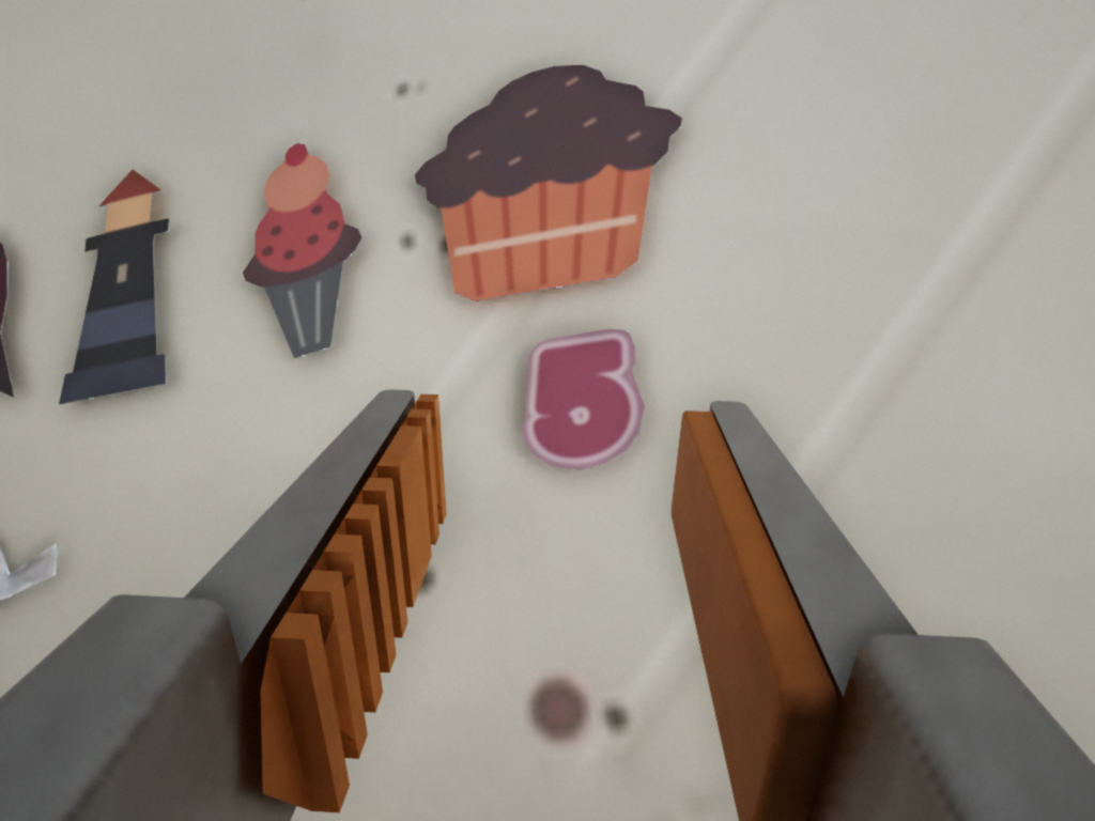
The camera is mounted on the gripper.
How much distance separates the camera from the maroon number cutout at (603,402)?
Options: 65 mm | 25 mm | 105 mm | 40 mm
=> 105 mm
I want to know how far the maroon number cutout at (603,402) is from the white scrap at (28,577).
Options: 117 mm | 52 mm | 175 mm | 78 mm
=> 117 mm
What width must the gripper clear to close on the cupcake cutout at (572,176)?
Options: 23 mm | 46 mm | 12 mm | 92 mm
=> 46 mm
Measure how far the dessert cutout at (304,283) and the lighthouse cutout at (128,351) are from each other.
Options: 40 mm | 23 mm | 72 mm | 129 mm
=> 40 mm
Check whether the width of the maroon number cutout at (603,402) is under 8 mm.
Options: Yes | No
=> No
